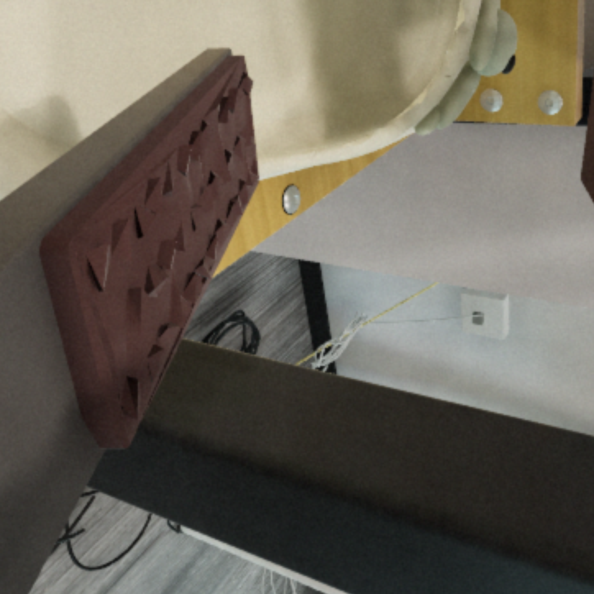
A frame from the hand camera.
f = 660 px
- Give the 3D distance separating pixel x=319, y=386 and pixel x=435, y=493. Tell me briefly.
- distance from pixel x=319, y=386 to pixel x=435, y=493 is roughly 3.4 cm
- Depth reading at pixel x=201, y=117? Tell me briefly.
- Pixel x=201, y=117 is at a depth of 7.3 cm.
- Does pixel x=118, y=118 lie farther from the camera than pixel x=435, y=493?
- no
